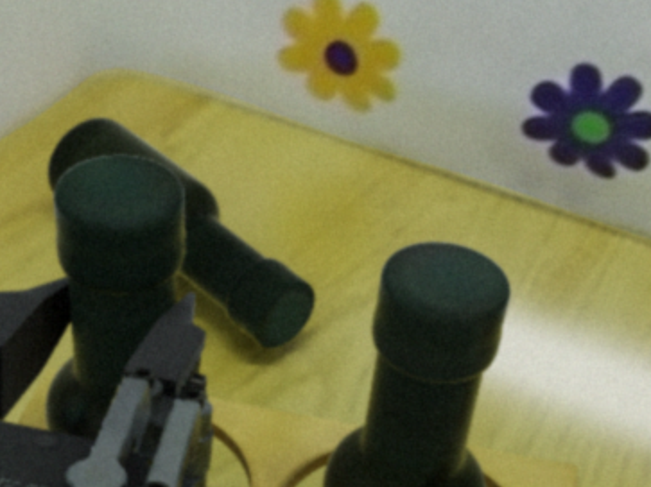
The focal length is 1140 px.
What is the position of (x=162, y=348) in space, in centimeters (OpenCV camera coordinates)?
(-3.8, 2.5, 26.7)

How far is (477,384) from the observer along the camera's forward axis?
0.291 m

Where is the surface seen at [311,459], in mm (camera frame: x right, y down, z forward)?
(-5, 69, 360)

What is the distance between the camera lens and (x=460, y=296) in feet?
0.901

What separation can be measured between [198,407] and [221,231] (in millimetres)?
254

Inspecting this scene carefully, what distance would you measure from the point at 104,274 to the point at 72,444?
0.061 m

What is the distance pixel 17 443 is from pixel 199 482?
4.4 centimetres

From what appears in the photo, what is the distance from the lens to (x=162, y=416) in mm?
249

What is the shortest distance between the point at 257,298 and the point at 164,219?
182 mm

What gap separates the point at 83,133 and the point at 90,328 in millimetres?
244

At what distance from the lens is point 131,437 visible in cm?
22.4

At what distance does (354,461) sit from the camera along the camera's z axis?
315 mm

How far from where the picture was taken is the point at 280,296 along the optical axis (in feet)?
1.478

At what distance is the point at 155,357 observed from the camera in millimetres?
263

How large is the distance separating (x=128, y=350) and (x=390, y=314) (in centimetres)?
7.0

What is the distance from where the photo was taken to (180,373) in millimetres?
258

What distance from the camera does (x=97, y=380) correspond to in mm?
301

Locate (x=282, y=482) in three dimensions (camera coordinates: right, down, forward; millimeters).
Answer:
(-13, 74, 351)
